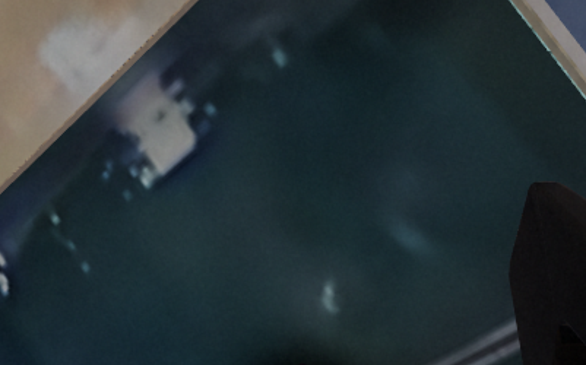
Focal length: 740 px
Prompt: What's the depth to the spot at pixel [70, 67]? I need it in cm. No need to be exact.
Response: 17

Prompt: Need depth of the spot at pixel [92, 66] from the camera. I need it in cm. No need to be exact.
Response: 17

Prompt: What distance is the spot at pixel [523, 225] from the camera at? I need it in cm. No need to be exact.
Response: 8

Prompt: What depth does the camera see the spot at pixel [104, 43] at? I need it in cm. No need to be exact.
Response: 16

Prompt: I'd like to know the distance between the spot at pixel [572, 241] and the spot at pixel [48, 62]. I need it in cm. No need to be exact.
Response: 14

Prompt: Is the spot at pixel [526, 244] farther from the camera than the spot at pixel [48, 62], or is it the other way around?
Response: spot at pixel [48, 62]

Prompt: Distance, the spot at pixel [523, 225] to the spot at pixel [92, 66]? I need it in cm. No need to be exact.
Response: 11

Prompt: The spot at pixel [572, 241] — depth? I need it in cm. No need to be exact.
Response: 7

